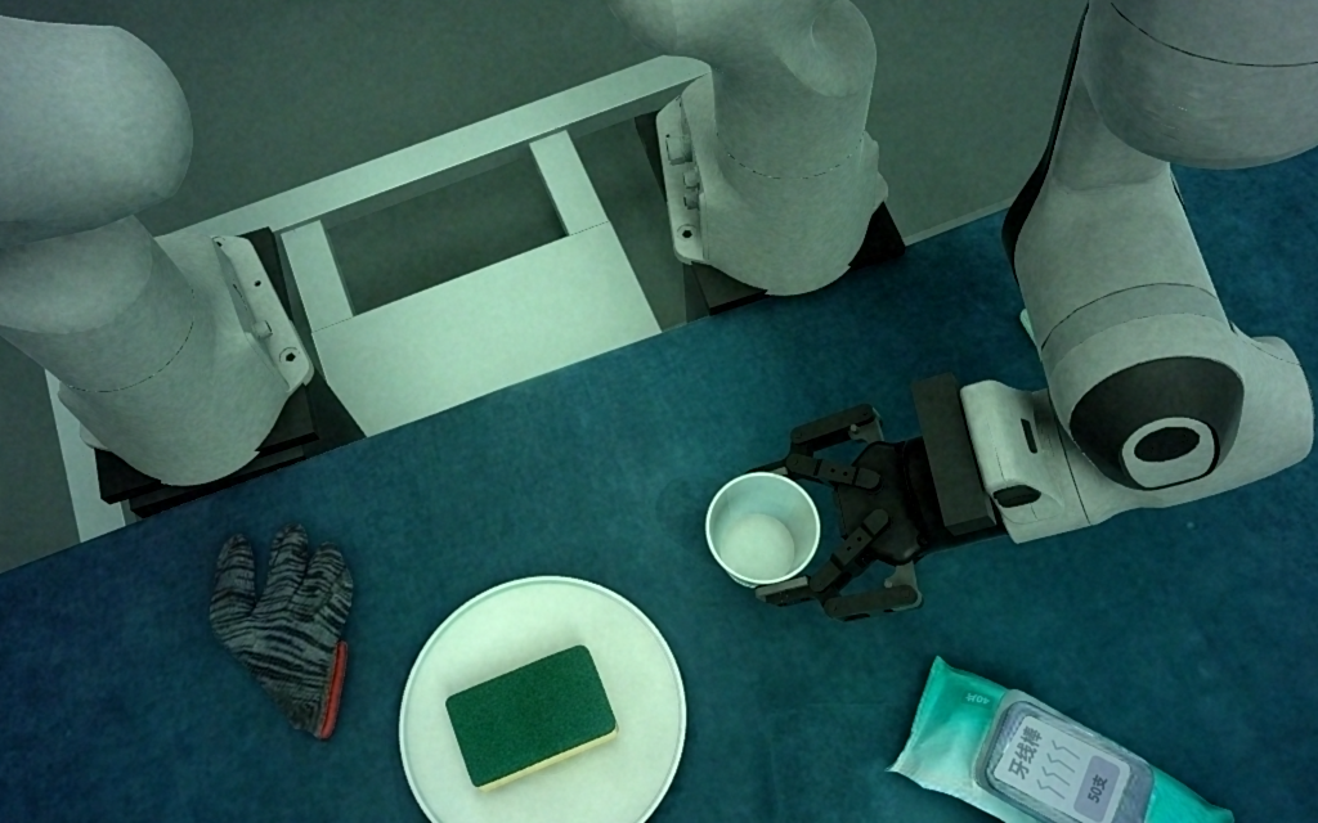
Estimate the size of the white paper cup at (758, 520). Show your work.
Real size ≈ 7.5 cm
Edges: (737, 477), (788, 578)
Size in the image = √((788 - 737)² + (578 - 477)²) = 113 px
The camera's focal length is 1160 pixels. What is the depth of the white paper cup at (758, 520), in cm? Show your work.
Distance = focal length · real size / size in the image = 1160 · 7.5 / 113 = 77.0 cm
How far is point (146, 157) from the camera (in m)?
0.610
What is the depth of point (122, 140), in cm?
59.7
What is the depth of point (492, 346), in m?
1.561
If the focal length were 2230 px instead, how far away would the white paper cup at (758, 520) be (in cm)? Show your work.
Distance = focal length · real size / size in the image = 2230 · 7.5 / 113 = 148.0 cm
